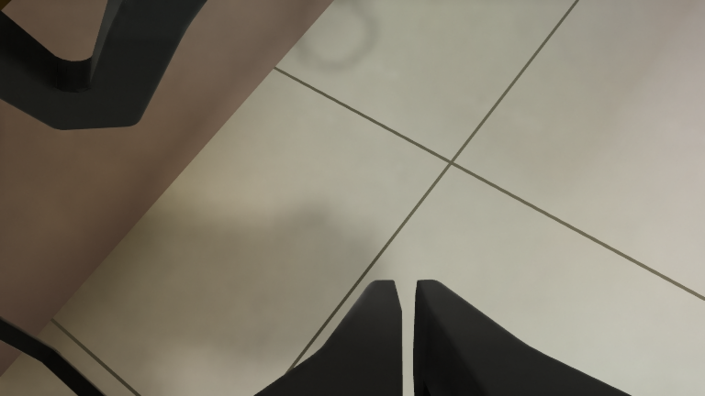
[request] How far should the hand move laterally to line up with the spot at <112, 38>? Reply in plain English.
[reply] 39 millimetres to the left or so.
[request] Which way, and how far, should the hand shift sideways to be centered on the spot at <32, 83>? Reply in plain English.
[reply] About 53 millimetres to the left.
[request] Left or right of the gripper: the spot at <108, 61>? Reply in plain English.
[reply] Hmm, left.
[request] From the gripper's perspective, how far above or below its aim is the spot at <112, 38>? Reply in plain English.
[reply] Should be 34 millimetres up.
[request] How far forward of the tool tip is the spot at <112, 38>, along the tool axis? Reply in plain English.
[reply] 16 millimetres in the pointing direction.
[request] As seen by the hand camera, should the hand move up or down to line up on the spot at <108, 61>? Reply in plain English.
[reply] It has to go up to point at the spot at <108, 61>.
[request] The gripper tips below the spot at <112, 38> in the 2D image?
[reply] Yes.
